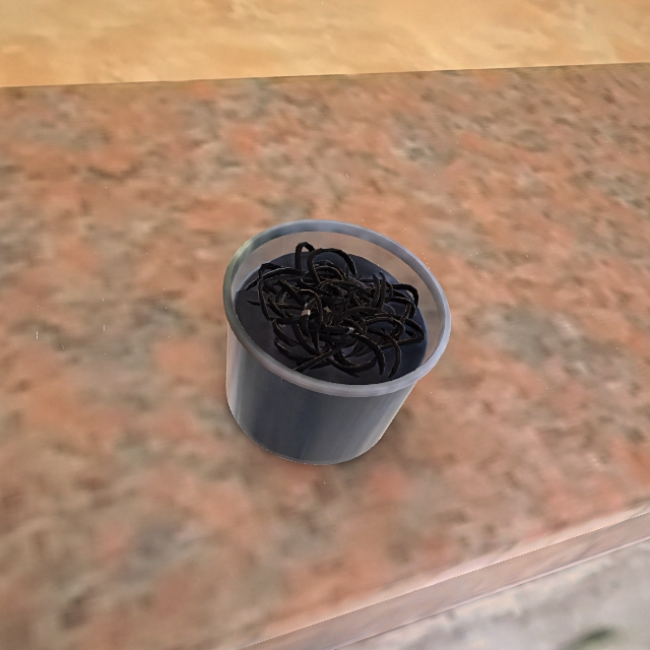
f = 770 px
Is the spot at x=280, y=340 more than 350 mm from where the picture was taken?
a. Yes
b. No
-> b.
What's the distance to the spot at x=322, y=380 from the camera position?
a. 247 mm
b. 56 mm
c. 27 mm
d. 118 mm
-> a.
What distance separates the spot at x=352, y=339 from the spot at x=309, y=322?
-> 16 mm.
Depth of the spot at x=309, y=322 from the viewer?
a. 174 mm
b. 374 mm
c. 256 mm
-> c.
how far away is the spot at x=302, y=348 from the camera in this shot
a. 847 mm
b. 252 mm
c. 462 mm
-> b.
